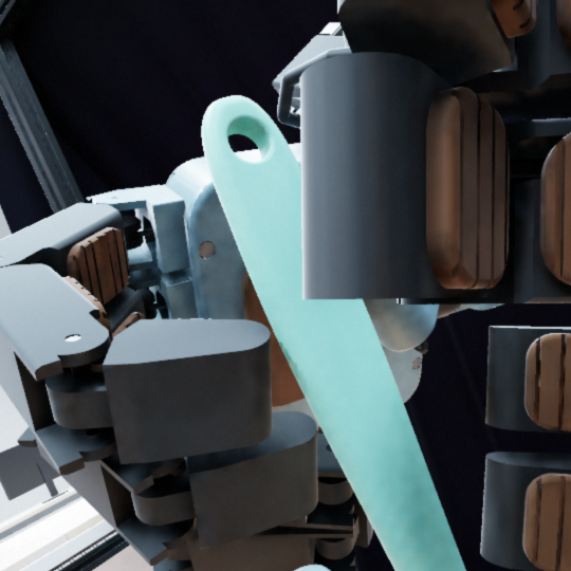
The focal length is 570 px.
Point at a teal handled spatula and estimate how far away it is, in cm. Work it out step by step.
Position in the image: (370, 398)
Edges: (313, 411), (392, 374)
Size in pixels = √((392 − 313)² + (411 − 374)²) = 87 px
True size ≈ 1.5 cm
Distance from the camera = focal length × true size ÷ size in pixels = 570 × 1.5 ÷ 87 = 9.8 cm
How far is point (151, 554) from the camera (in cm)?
11.0
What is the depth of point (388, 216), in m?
0.05
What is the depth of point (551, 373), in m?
0.10
